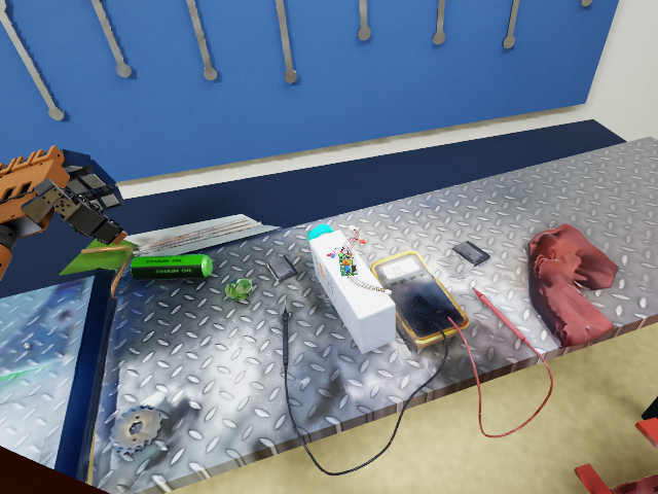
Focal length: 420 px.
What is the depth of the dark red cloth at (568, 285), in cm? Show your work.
True size ≈ 14.7 cm
Opposite edges: (527, 286), (611, 284)
Size in pixels = √((611 − 527)² + (286 − 284)²) = 84 px
Depth = focal length × true size / size in pixels = 420 × 14.7 / 84 = 73.5 cm
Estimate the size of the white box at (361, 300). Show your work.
True size ≈ 22.2 cm
Opposite edges: (322, 234), (387, 343)
Size in pixels = √((387 − 322)² + (343 − 234)²) = 127 px
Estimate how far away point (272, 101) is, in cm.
109.1
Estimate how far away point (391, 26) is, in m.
1.021
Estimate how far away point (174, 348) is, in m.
0.728
